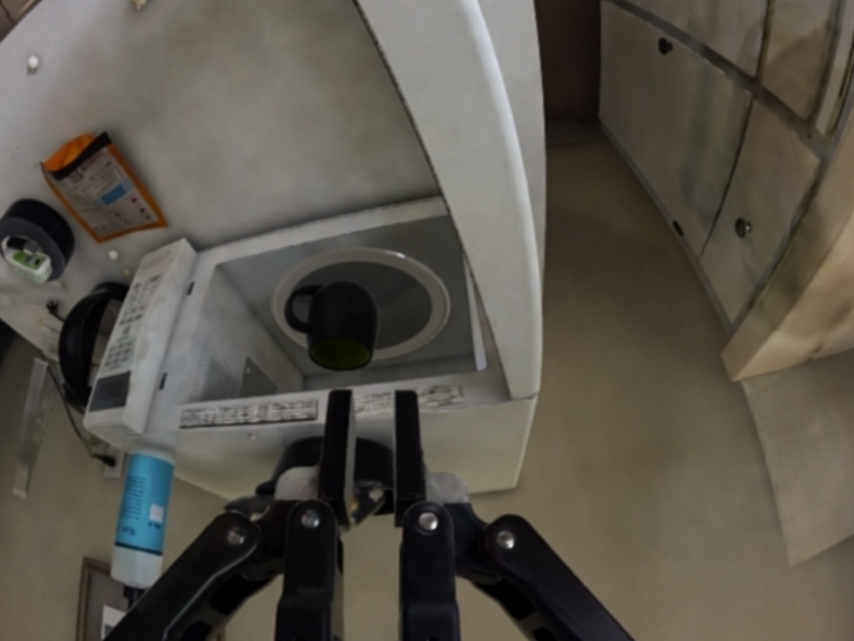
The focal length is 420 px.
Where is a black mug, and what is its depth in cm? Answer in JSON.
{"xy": [341, 305], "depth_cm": 53.6}
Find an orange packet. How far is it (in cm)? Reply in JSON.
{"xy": [100, 194], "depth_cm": 45.0}
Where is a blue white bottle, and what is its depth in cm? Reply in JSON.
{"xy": [142, 562], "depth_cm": 37.1}
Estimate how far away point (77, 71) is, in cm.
32.9
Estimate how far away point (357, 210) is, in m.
0.552
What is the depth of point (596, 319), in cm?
75.0
